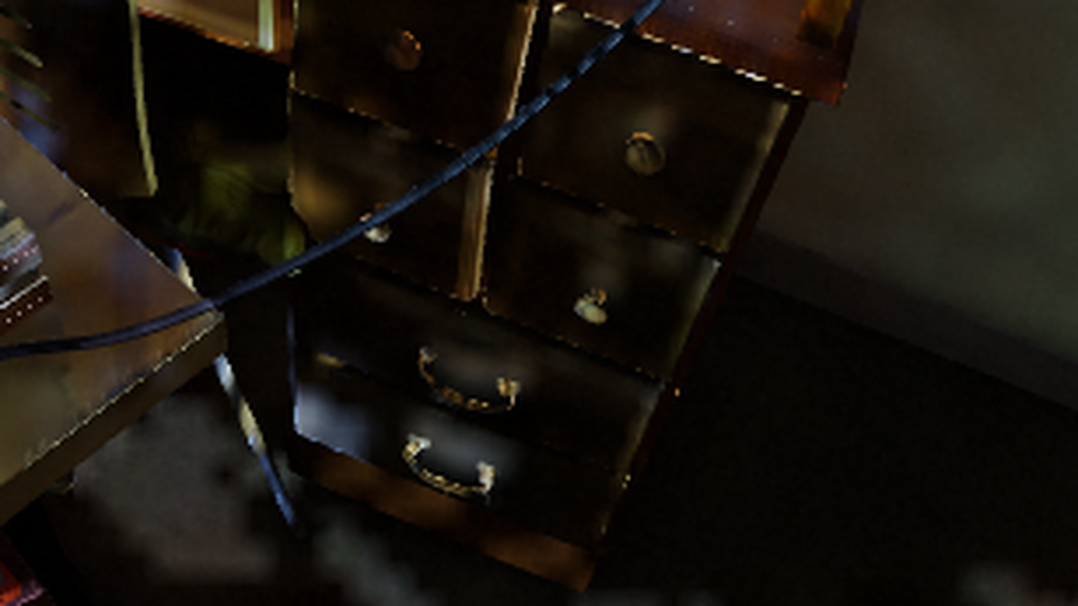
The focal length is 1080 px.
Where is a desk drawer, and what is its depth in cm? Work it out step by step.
Position in the image: (572, 278)
Edge pixels: (497, 240), (699, 317)
Span in pixels = sqrt((699 - 497)^2 + (317 - 240)^2) = 216 px
Physical span ≈ 16.6 cm
Distance from the camera = focal length * physical span / span in pixels = 1080 * 16.6 / 216 = 83.0 cm
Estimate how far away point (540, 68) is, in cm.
70.3
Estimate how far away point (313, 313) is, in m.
0.969
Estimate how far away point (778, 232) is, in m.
1.524
